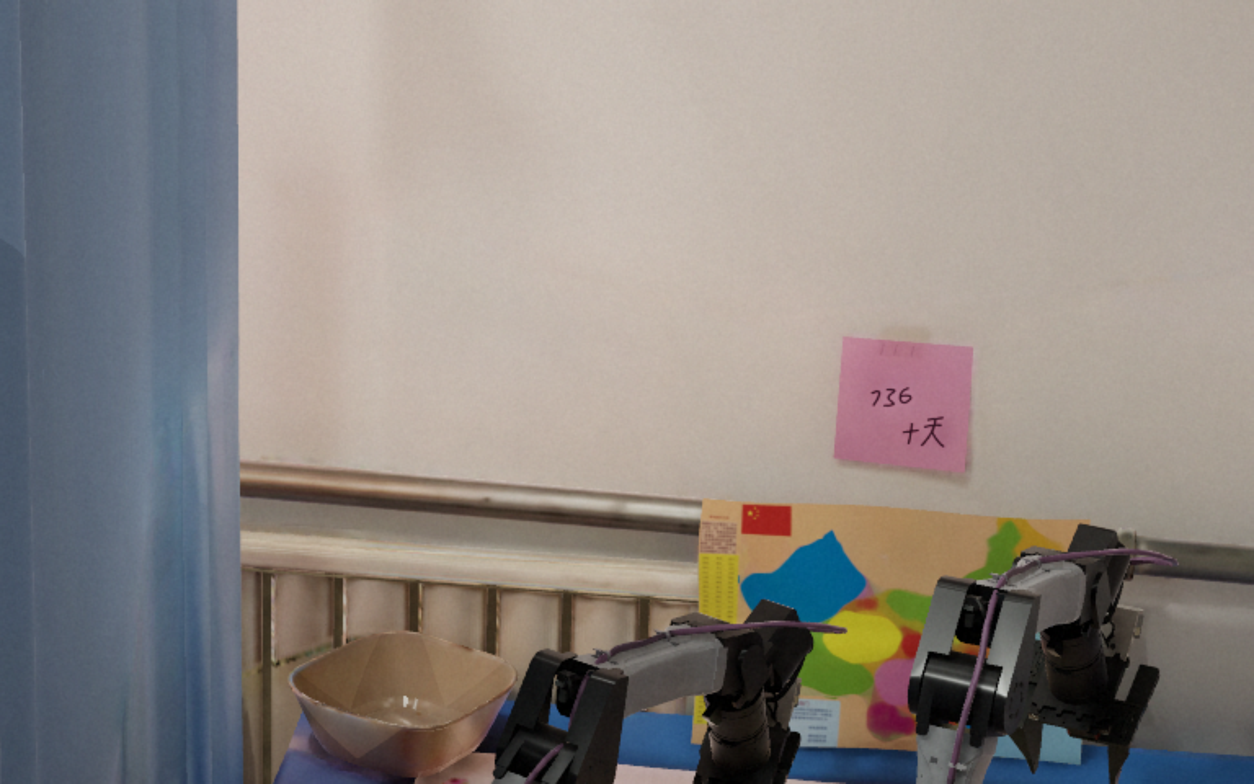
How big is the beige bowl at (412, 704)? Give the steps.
Real size ≈ 21.5 cm
Opposite edges: (292, 669), (489, 729)
Apparent size = √((489 − 292)² + (729 − 669)²) = 206 px
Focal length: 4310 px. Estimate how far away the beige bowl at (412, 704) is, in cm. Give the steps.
Distance = focal length × real size / apparent size = 4310 × 21.5 / 206 = 449.8 cm
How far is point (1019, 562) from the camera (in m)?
3.968
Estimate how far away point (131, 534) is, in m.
3.817
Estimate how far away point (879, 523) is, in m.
4.486
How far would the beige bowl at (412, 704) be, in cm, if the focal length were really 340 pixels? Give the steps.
Distance = focal length × real size / apparent size = 340 × 21.5 / 206 = 35.5 cm
